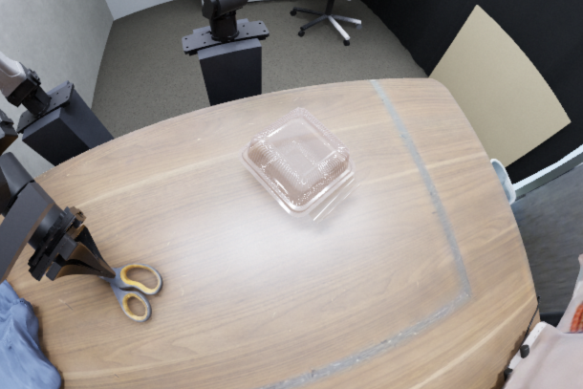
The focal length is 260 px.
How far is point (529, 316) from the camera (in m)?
0.35
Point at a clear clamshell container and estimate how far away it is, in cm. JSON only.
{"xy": [285, 152], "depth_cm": 31.1}
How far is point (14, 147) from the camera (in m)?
0.66
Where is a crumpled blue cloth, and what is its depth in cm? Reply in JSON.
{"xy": [10, 329], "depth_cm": 21.2}
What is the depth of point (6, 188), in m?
0.14
